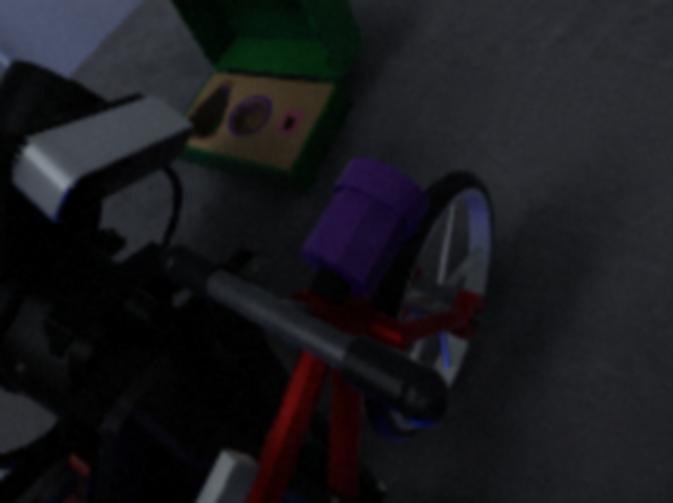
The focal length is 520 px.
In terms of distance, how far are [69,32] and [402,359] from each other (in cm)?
125.6

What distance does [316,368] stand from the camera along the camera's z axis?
144mm

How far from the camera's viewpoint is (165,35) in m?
0.467

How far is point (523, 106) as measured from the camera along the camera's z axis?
0.301 metres

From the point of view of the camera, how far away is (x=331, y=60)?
307 mm

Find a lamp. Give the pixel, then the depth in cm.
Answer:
(368, 251), 13.7 cm

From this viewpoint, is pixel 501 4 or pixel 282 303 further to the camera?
pixel 501 4

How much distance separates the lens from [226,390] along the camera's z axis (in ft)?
0.677

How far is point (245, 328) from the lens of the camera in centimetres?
20.1

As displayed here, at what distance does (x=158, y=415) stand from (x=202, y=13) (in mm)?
290

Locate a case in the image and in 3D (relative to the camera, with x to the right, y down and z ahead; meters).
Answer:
[257, 16], at (-0.058, -0.171, 0.348)

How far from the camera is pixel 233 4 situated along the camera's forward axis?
0.347 m

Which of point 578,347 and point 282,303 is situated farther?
point 578,347

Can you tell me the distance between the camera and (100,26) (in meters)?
1.101

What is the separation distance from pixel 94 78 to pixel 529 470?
0.472 m

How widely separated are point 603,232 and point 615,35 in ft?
0.396

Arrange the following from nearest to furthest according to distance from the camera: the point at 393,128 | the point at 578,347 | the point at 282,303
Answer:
1. the point at 282,303
2. the point at 578,347
3. the point at 393,128

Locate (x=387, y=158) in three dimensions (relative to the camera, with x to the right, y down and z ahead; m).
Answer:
(0.027, -0.058, 0.316)

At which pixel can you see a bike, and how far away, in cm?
[245, 489], 13.2 cm

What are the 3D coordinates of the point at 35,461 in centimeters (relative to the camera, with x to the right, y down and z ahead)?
(-9.2, 6.1, 16.3)
